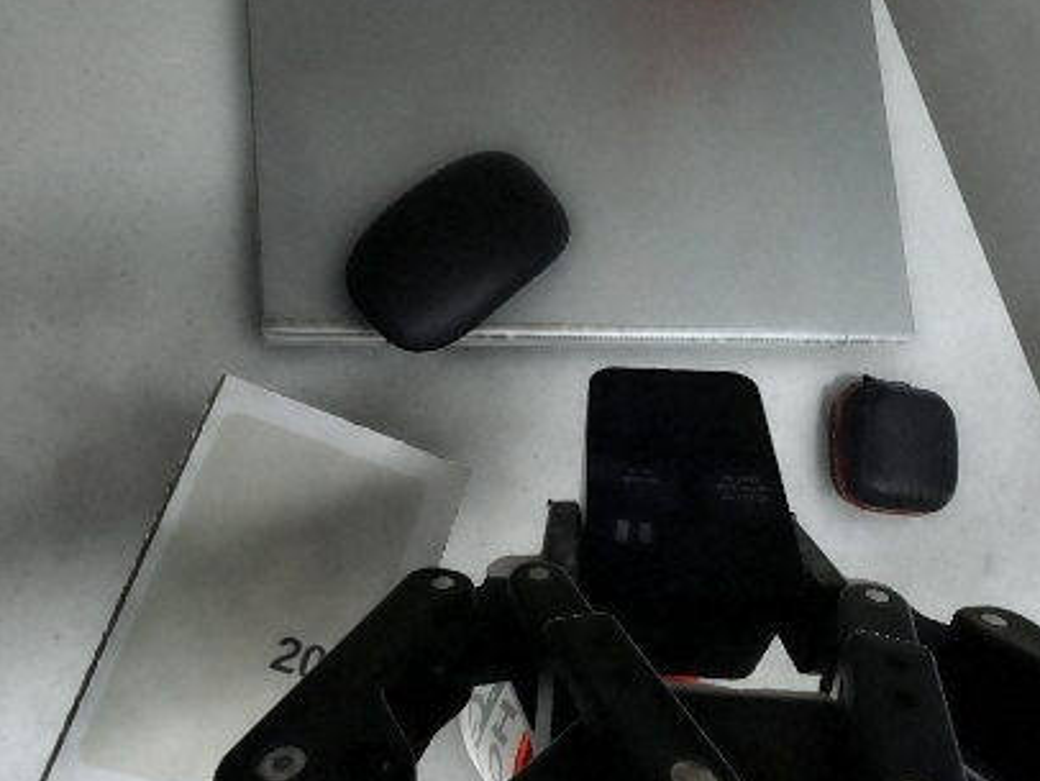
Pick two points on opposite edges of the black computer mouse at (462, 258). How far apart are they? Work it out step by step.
Actual size ≈ 6.0 cm
Edges: (406, 192), (501, 305)
Apparent size = √((501 - 406)² + (305 - 192)²) = 148 px
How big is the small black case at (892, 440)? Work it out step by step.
Actual size ≈ 7.4 cm
Edges: (892, 381), (892, 514)
Apparent size = 514 - 381 = 133 px
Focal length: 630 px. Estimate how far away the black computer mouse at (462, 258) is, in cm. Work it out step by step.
Distance = focal length × actual size / apparent size = 630 × 6.0 / 148 = 25.5 cm
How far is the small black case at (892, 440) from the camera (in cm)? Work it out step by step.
Distance = focal length × actual size / apparent size = 630 × 7.4 / 133 = 35.1 cm
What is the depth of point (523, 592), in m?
0.117
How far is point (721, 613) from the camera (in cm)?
13.5
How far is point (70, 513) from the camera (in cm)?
25.6
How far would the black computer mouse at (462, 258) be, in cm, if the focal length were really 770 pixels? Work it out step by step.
Distance = focal length × actual size / apparent size = 770 × 6.0 / 148 = 31.2 cm
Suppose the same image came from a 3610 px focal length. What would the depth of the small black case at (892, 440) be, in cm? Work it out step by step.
Distance = focal length × actual size / apparent size = 3610 × 7.4 / 133 = 200.9 cm
